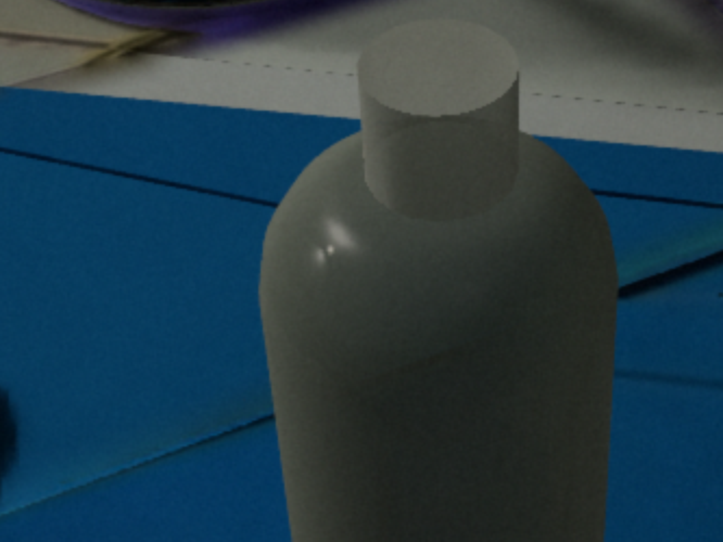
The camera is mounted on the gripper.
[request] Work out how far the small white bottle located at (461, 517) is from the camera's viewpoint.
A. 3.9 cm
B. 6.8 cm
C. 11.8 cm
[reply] C. 11.8 cm
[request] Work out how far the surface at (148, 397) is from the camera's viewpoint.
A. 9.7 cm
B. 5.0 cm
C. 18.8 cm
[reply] C. 18.8 cm
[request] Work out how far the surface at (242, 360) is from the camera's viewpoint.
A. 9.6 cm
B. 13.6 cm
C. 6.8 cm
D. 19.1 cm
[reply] D. 19.1 cm
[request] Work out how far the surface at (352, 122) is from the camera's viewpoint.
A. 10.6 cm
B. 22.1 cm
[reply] B. 22.1 cm
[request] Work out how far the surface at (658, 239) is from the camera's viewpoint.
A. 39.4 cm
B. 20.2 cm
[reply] B. 20.2 cm
